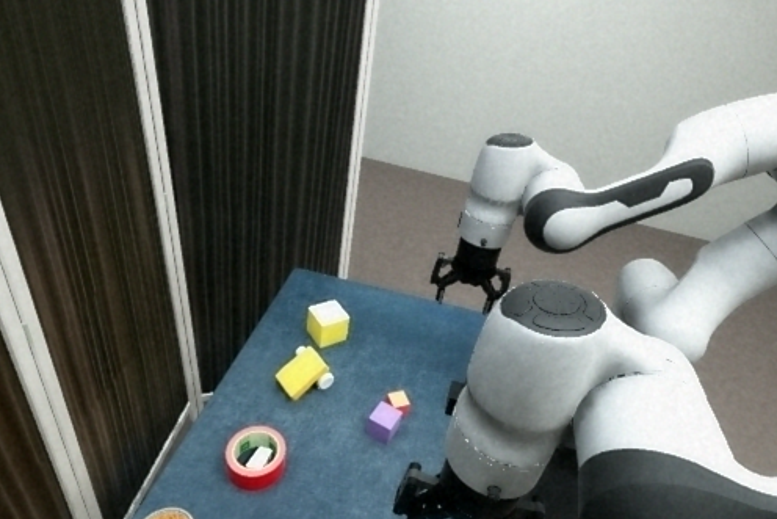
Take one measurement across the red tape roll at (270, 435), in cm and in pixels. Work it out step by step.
Actual span ≈ 10.9 cm
Edge pixels: (255, 426), (255, 490)
Span in the image = 490 - 426 = 64 px
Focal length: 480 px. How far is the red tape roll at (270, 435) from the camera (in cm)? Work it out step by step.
Distance from the camera = focal length · actual span / span in the image = 480 · 10.9 / 64 = 81.8 cm
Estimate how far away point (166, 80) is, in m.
1.079
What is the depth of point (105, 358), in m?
1.088
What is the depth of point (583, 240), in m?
0.690
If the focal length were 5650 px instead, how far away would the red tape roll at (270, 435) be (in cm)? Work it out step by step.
Distance from the camera = focal length · actual span / span in the image = 5650 · 10.9 / 64 = 962.3 cm
